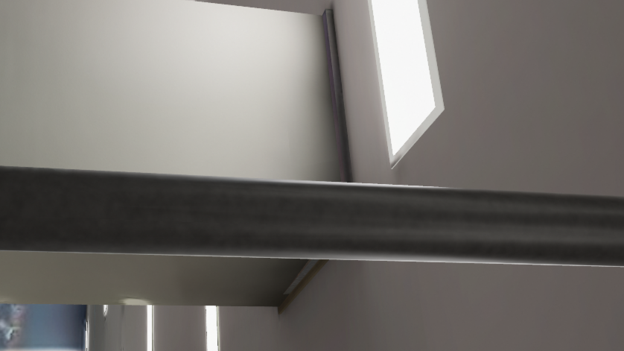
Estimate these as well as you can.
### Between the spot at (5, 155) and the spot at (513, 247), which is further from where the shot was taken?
The spot at (5, 155).

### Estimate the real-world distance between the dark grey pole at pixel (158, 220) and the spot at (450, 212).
6.7 centimetres.

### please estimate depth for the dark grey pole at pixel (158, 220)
17.6 centimetres.

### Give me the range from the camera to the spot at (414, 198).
19.5 centimetres.

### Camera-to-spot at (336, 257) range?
19.2 centimetres.

